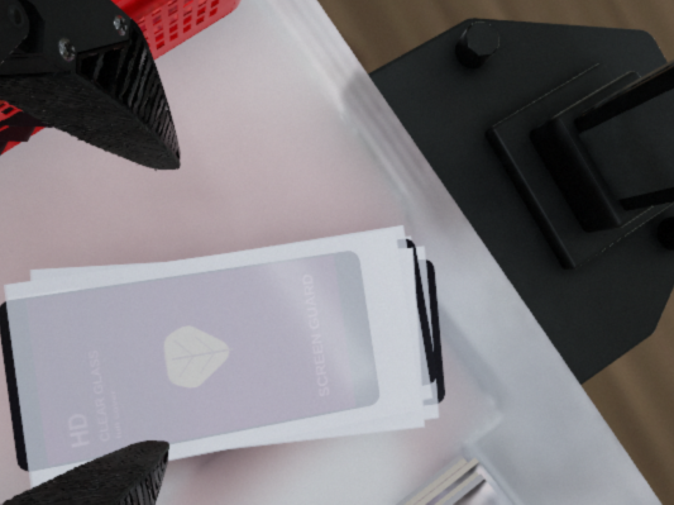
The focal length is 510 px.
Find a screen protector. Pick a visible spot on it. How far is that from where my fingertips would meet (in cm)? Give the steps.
Where the fingertips would meet: pixel (187, 301), depth ≈ 19.7 cm
Screen protector: pixel (436, 356), depth ≈ 26.4 cm
Forward = object depth − fingertip depth = 26.4 − 19.7 = 6.7 cm
Right of the fingertips ≈ 10.6 cm
Down from the fingertips ≈ 3.4 cm
Total distance = √(forward² + right² + down²) = √(6.7² + 10.6² + 3.4²) = 13.0 cm
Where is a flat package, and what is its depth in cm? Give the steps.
Position in the image: (421, 255)
Edge pixels: (420, 247), (432, 333)
Apparent span = √((432 − 420)² + (333 − 247)²) = 87 px
Real span ≈ 4.5 cm
Distance = focal length × real span ÷ apparent span = 510 × 4.5 ÷ 87 = 26.4 cm
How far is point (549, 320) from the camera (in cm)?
79.3
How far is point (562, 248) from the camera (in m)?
0.773
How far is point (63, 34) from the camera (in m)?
0.111
